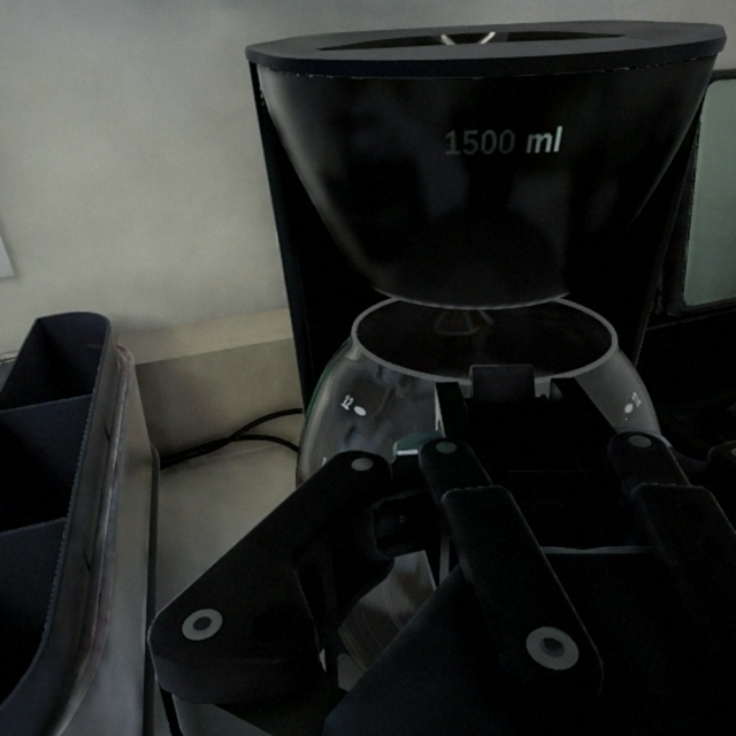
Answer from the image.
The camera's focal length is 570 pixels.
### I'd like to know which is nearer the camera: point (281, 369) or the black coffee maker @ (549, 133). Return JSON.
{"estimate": "black coffee maker @ (549, 133)"}

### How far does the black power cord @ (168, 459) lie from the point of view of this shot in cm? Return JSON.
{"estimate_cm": 47.1}

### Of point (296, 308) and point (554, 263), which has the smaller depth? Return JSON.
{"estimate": "point (554, 263)"}

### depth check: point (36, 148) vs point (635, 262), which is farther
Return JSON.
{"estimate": "point (36, 148)"}

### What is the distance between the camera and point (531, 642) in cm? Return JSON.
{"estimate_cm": 7.0}

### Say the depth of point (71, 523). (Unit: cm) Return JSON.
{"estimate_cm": 21.2}

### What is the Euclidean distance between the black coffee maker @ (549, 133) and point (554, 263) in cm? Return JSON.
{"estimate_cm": 5.3}

